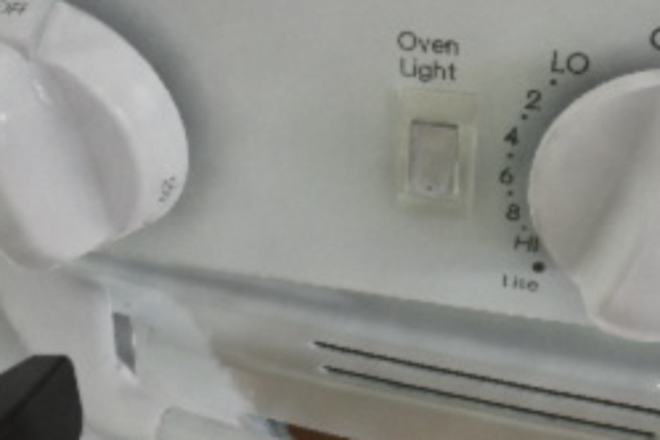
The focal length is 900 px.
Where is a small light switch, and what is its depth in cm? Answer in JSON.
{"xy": [443, 139], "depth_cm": 18.8}
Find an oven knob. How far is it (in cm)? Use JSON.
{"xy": [104, 170], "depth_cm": 19.1}
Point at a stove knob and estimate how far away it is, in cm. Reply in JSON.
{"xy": [608, 181], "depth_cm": 17.0}
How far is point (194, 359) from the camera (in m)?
0.328
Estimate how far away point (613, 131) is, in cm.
16.5
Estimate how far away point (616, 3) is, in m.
0.166
